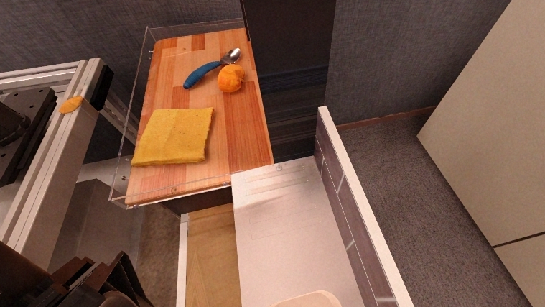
Operator: Does the yellow cloth at [161, 131] lie beyond 90 centimeters of the camera?
Robot: No
Operator: Who's farther from the camera here, the orange toy pumpkin at [233, 82] or the spoon at [232, 55]? Answer in a sentence.
Robot: The spoon is the more distant one.
Operator: What distance is pixel [173, 249] from the camera at? Tell me briefly.
Robot: 81.2 centimeters, roughly.
Operator: Range to pixel [404, 234]? Tell me briefly.
Robot: Roughly 73.5 centimeters from the viewpoint.
Operator: How far is the spoon at [232, 55] located from the yellow cloth at [161, 131]? Answer in a sentence.
Robot: The distance is about 22.0 centimeters.
Operator: Are the camera and pixel [311, 78] less than 30 centimeters apart?
Robot: Yes
